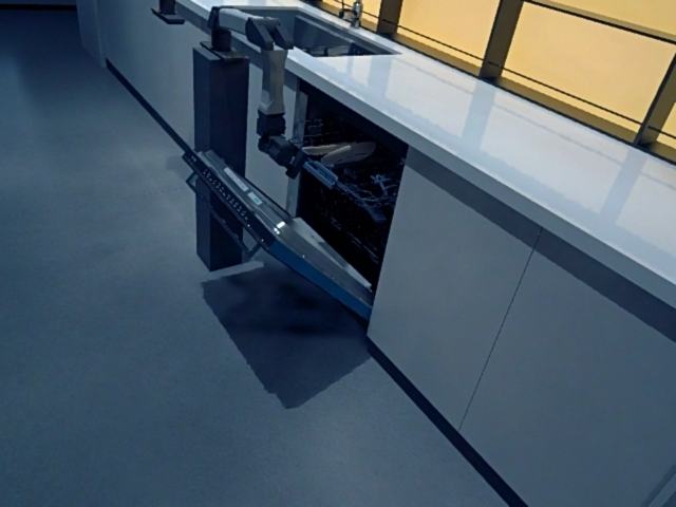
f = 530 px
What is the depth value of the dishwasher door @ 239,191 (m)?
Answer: Around 1.53 m
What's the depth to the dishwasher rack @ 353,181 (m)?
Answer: Around 1.80 m
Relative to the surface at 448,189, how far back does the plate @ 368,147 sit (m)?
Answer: Around 0.37 m
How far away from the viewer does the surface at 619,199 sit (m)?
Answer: Around 1.20 m
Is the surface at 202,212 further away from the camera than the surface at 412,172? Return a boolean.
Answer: True
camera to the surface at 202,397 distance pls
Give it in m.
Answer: Around 1.63 m
